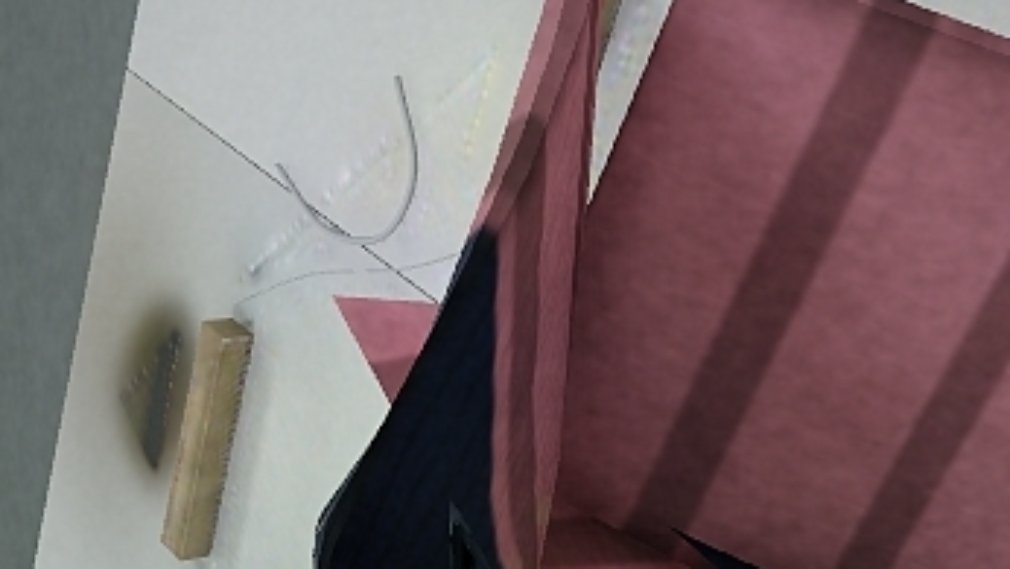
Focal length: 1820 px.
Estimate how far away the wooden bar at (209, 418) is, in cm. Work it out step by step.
True span ≈ 18.5 cm
Edge pixels: (181, 560), (230, 318)
Span in the image = √((230 − 181)² + (560 − 318)²) = 247 px
Distance from the camera = focal length × true span ÷ span in the image = 1820 × 18.5 ÷ 247 = 136.3 cm
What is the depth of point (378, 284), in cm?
116.5
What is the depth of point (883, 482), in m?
0.217
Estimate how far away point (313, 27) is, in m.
1.199
